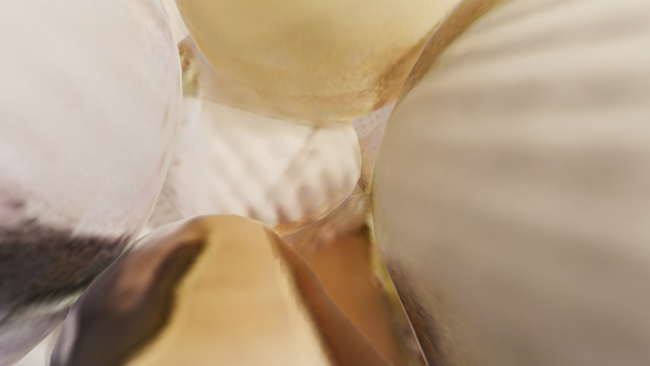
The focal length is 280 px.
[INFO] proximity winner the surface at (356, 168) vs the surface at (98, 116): the surface at (98, 116)
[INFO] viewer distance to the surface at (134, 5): 1.8 inches
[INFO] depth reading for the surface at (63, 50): 1.4 inches
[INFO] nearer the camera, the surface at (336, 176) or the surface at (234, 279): the surface at (234, 279)
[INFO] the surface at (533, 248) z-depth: 1.1 inches
